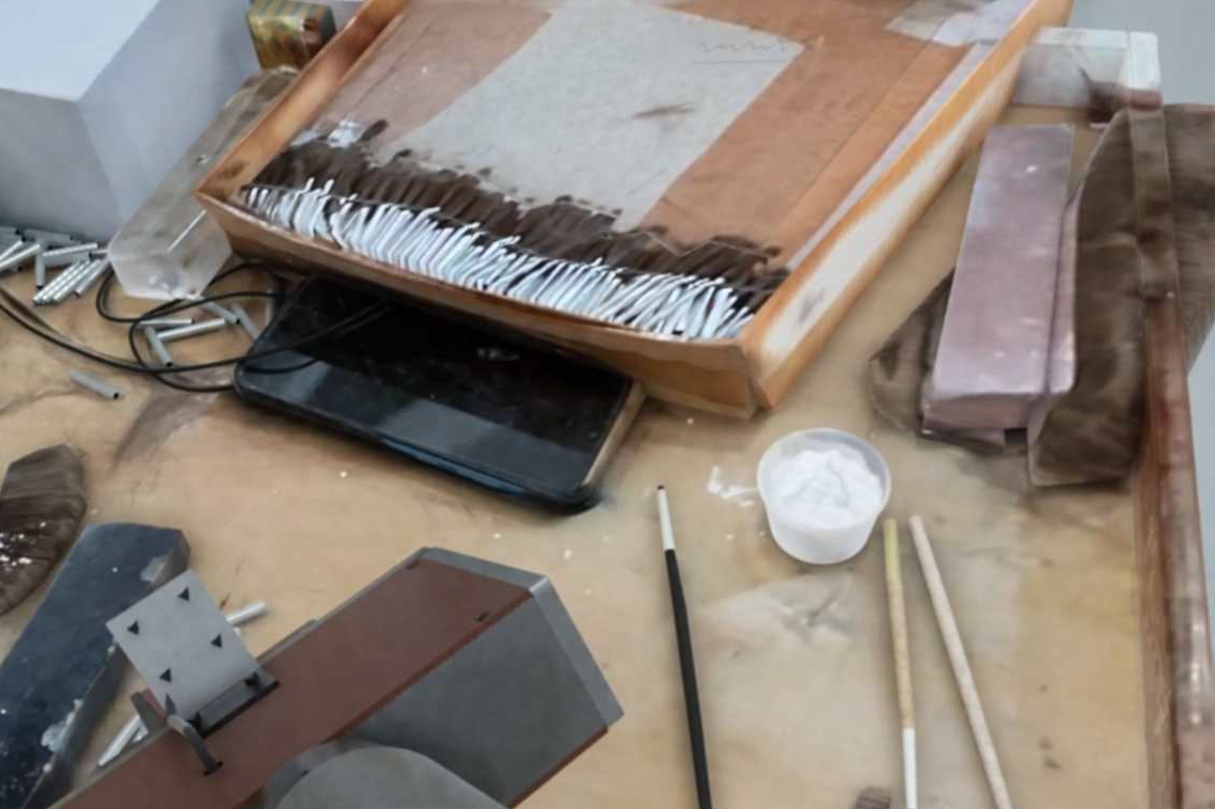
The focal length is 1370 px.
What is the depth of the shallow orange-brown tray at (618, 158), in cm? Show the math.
Real span ≈ 34.6 cm
Edges: (241, 137), (952, 178)
Span in the image = √((952 − 241)² + (178 − 137)²) = 712 px
Depth = focal length × real span ÷ span in the image = 1370 × 34.6 ÷ 712 = 66.6 cm
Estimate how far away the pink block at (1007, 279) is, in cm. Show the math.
Real span ≈ 4.1 cm
Edges: (955, 271), (1054, 287)
Span in the image = √((1054 − 955)² + (287 − 271)²) = 100 px
Depth = focal length × real span ÷ span in the image = 1370 × 4.1 ÷ 100 = 56.2 cm
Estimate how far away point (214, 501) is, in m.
0.59
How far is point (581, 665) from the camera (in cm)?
34.5
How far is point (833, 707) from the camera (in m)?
0.50
